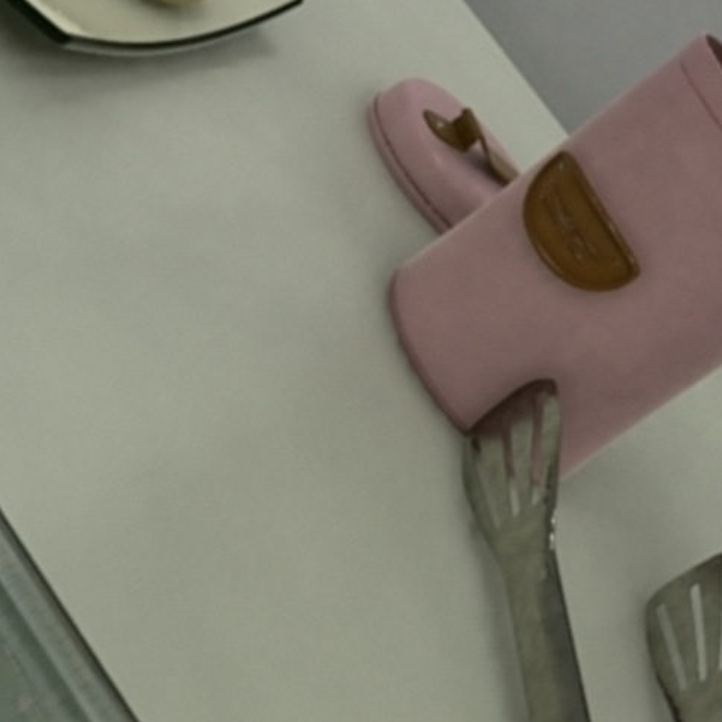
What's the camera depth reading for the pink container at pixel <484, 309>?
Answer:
around 50.2 cm
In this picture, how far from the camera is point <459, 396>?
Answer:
around 50.9 cm
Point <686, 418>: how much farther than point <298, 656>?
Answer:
around 38.9 cm
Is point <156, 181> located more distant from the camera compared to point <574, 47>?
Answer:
no
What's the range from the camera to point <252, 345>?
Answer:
around 43.7 cm
